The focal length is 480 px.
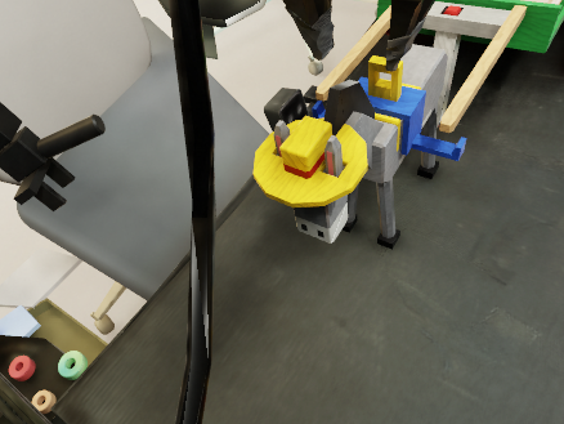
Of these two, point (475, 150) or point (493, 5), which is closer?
point (493, 5)

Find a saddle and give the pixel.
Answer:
(398,102)

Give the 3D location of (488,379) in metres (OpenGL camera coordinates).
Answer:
(0.167, -0.137, -0.401)

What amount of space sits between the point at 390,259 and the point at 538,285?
0.413 feet

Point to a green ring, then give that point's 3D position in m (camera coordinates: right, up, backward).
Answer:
(74,373), at (-0.280, -0.217, -0.608)

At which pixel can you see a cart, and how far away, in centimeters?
[488,23], 44.6 centimeters

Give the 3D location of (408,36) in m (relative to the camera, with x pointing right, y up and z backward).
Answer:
(0.069, 0.096, -0.276)

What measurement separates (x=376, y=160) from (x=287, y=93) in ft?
0.736

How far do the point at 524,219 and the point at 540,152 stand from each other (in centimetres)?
9.0

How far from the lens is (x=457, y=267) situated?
464 mm

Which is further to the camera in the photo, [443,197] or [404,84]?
[443,197]

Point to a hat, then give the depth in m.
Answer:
(300, 155), 0.287 m

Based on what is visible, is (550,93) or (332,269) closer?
(332,269)

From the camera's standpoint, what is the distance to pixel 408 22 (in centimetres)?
26.9

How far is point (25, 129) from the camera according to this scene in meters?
0.527

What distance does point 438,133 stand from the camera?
0.568m

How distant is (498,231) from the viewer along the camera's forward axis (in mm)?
481

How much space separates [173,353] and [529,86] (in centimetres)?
50.0

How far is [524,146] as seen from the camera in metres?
0.539

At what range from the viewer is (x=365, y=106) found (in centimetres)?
35.4

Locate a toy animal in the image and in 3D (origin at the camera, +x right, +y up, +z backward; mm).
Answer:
(352, 99), at (46, 74, -329)

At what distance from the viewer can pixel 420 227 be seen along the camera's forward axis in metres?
0.496
